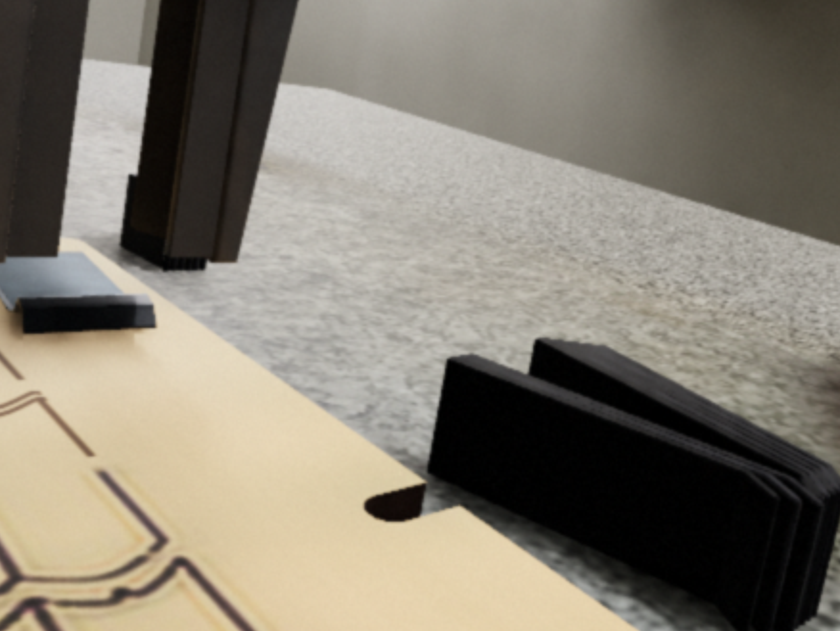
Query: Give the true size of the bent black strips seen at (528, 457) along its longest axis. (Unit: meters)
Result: I make the bent black strips seen at (528, 457) about 0.067 metres.
